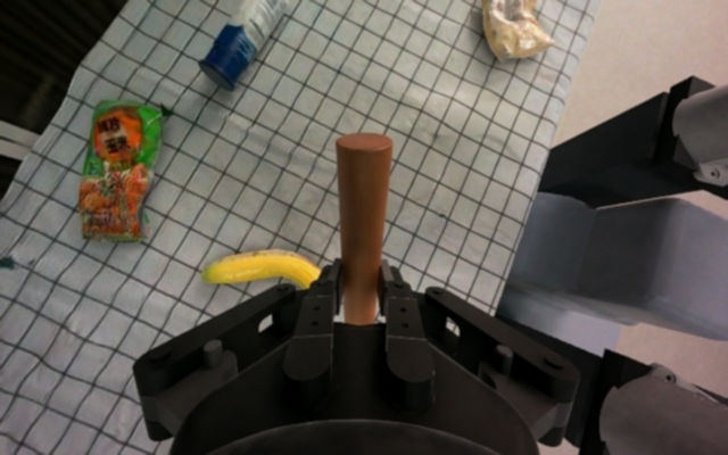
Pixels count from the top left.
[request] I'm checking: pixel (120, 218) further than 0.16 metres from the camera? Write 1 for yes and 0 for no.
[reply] 1
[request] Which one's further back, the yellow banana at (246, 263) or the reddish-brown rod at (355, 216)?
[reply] The yellow banana
